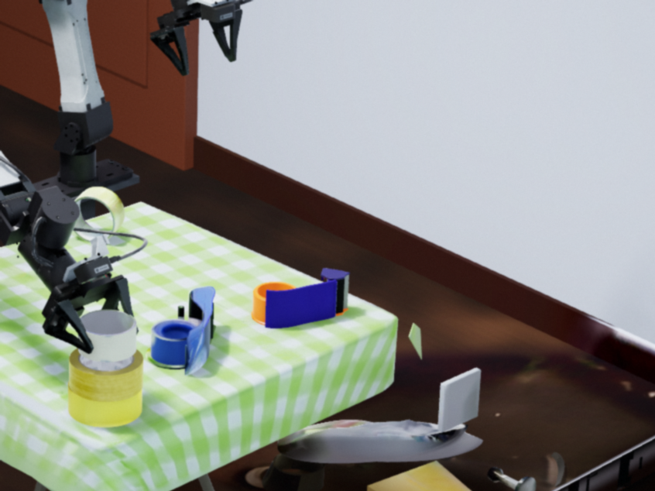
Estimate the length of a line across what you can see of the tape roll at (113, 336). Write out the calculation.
Actual span ~ 7.1 cm
Edges: (88, 336), (136, 336)
Span in pixels = 136 - 88 = 48 px
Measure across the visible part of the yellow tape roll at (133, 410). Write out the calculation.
Actual span ~ 10.7 cm
Edges: (68, 403), (141, 410)
Span in pixels = sqrt((141 - 68)**2 + (410 - 403)**2) = 73 px
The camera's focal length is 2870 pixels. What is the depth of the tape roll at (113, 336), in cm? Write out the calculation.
Depth = focal length * actual span / span in pixels = 2870 * 7.1 / 48 = 424.5 cm
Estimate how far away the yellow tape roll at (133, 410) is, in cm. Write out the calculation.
Depth = focal length * actual span / span in pixels = 2870 * 10.7 / 73 = 420.7 cm
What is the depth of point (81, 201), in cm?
488.2
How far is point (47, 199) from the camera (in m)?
4.137
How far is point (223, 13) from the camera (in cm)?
453.8
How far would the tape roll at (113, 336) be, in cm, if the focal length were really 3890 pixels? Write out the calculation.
Depth = focal length * actual span / span in pixels = 3890 * 7.1 / 48 = 575.4 cm
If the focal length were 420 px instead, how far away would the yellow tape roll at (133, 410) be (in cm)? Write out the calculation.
Depth = focal length * actual span / span in pixels = 420 * 10.7 / 73 = 61.6 cm
